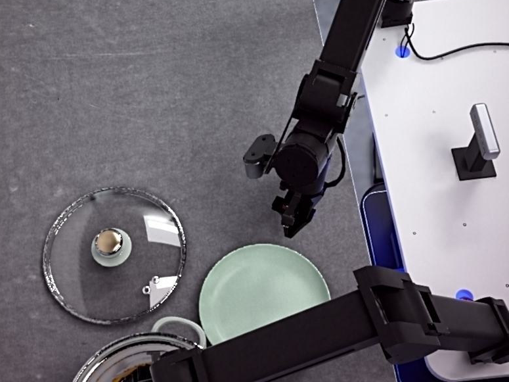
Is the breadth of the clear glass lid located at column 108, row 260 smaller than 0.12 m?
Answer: nope
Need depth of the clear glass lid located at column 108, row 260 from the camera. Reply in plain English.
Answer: The z-distance from the camera to the clear glass lid located at column 108, row 260 is 1.23 m.
